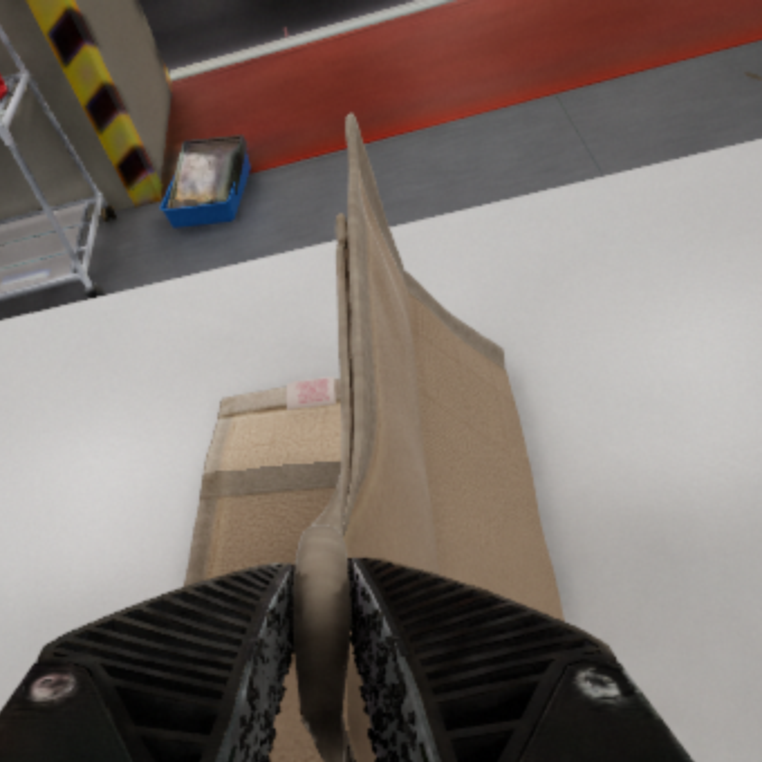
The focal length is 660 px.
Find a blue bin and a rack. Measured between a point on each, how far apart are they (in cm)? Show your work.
Blue bin: at (191, 198), depth ≈ 189.4 cm
Rack: at (25, 270), depth ≈ 186.7 cm
Offset in the image plane ≈ 50.6 cm
Depth offset = 189.4 - 186.7 = 2.7 cm
Distance = sqrt(offset in the image plane^2 + depth offset^2) = sqrt(50.6^2 + 2.7^2) = 50.7 cm
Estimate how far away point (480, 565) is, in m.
0.237
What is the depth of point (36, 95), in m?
1.735
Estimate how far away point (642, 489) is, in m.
0.302
